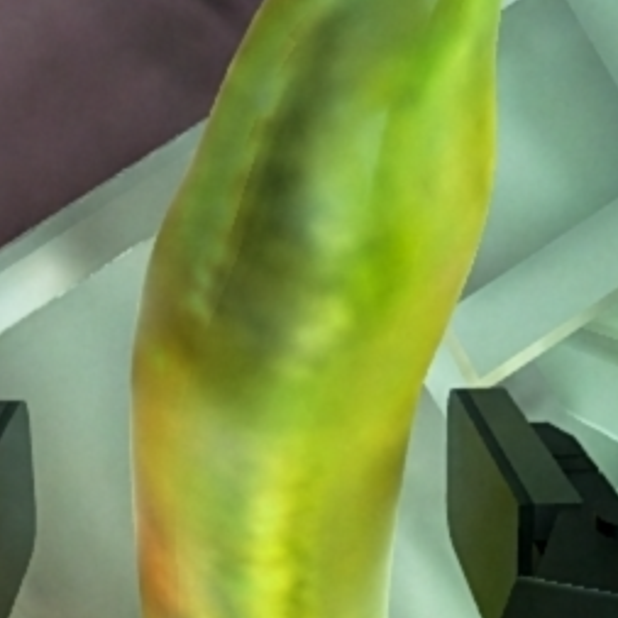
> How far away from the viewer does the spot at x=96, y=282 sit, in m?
0.191 m from the camera.
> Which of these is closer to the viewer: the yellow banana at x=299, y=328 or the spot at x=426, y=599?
It looks like the yellow banana at x=299, y=328 is nearer.
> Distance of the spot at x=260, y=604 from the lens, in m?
Estimated at 0.146 m.
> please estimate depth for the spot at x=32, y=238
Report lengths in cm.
Estimated at 13.6 cm.
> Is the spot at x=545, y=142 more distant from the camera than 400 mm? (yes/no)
no
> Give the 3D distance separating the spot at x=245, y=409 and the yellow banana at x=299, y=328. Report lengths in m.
Roughly 0.015 m.
